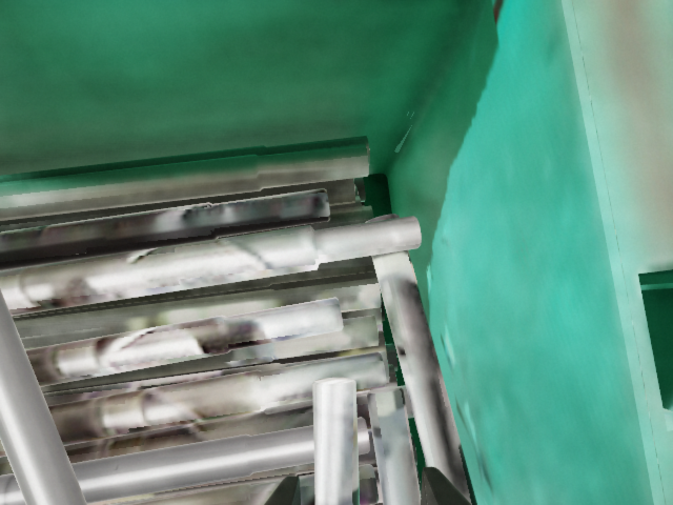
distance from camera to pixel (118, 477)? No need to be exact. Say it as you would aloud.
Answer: Thirteen centimetres.
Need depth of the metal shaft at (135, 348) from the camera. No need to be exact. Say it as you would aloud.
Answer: Thirteen centimetres.
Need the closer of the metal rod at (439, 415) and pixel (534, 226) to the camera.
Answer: Pixel (534, 226).
